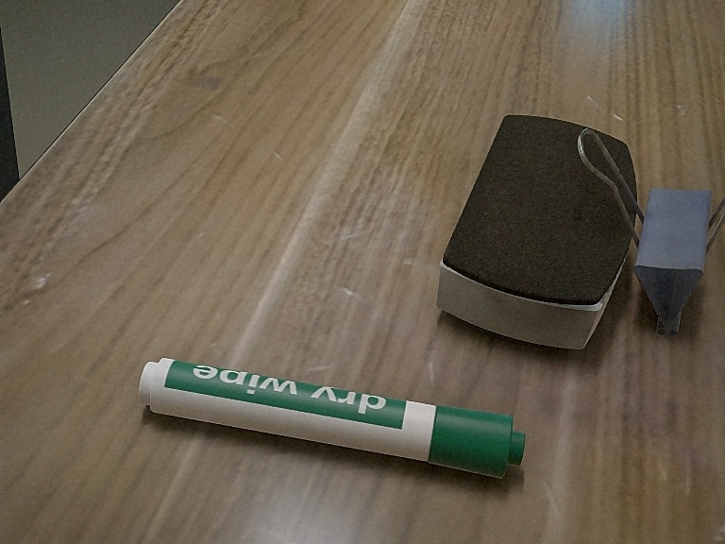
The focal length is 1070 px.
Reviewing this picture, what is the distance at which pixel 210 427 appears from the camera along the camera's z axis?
0.325m

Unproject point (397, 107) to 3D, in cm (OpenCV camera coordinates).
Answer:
(1.6, -7.4, 48.4)

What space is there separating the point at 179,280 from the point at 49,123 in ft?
5.746

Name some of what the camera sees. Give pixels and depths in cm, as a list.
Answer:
- grey paper clamp [671,235]: 37.6 cm
- green marker pen [190,388]: 31.6 cm

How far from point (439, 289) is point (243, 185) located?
103 millimetres

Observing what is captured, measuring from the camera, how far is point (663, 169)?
0.465m

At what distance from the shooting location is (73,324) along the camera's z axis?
13.95 inches

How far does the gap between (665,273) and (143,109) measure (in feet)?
0.748

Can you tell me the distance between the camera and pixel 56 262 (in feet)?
1.240

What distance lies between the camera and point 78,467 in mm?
309

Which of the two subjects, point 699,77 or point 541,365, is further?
point 699,77

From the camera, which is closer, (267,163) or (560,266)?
(560,266)

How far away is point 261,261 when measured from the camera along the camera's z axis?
1.278 ft

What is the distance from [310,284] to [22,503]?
5.05 inches

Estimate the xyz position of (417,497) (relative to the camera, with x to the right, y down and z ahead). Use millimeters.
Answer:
(16, 66, 312)

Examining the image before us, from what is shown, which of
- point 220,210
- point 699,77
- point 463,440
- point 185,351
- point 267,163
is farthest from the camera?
point 699,77

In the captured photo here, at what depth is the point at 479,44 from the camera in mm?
539

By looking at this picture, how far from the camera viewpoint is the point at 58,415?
0.323 metres
